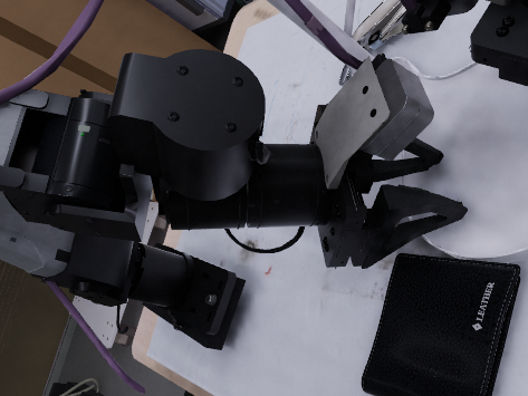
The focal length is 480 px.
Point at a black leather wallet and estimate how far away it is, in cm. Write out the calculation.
Pixel: (418, 346)
Endpoints: (378, 323), (502, 352)
Size in the image = sqrt((502 - 378)^2 + (352 - 323)^2) = 127 px
True size ≈ 9.6 cm
Depth = focal length * true size / size in the image = 480 * 9.6 / 127 = 36.3 cm
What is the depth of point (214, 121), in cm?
22.9
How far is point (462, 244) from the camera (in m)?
0.35
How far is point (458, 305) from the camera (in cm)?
33.3
